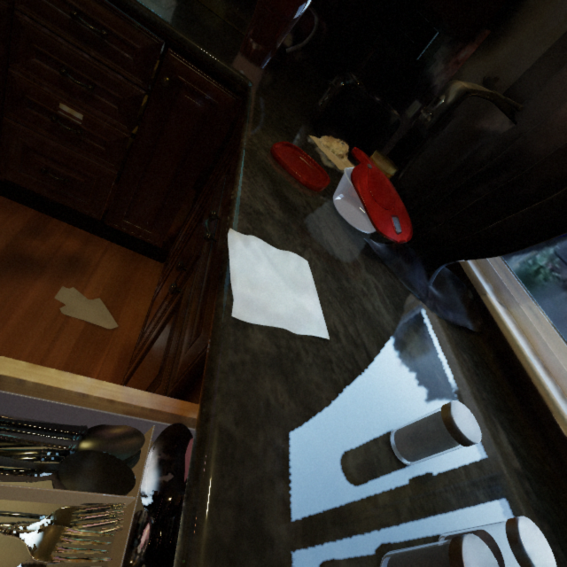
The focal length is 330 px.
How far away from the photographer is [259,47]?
3.811 ft

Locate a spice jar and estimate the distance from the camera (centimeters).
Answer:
[421, 444], 36.1 centimeters

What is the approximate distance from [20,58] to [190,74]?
495 millimetres

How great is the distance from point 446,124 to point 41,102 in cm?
122.8

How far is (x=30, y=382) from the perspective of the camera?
307 millimetres

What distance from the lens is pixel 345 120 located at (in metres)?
1.05

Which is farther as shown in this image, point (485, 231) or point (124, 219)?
point (124, 219)

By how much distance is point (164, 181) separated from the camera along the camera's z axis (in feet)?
4.14

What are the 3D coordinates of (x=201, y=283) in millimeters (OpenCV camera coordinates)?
(-149, -1, 596)

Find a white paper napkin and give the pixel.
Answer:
[296,305]

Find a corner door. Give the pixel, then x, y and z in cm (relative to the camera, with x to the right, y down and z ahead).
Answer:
[182, 104], at (-33.3, -58.9, 107.9)

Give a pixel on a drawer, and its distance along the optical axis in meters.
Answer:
(27, 44), 0.957 meters

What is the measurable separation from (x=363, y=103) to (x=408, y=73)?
1.764 ft

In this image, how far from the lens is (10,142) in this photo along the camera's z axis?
1144 mm

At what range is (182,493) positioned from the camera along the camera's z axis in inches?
13.61

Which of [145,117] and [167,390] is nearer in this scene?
[167,390]

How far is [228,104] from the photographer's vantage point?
1084mm

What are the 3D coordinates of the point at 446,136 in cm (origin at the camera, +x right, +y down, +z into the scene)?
(41.0, -37.0, 83.0)

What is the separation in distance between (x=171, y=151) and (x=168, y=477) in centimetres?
111.4

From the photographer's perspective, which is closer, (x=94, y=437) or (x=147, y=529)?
(x=147, y=529)

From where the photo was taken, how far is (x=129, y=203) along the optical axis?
133.3cm
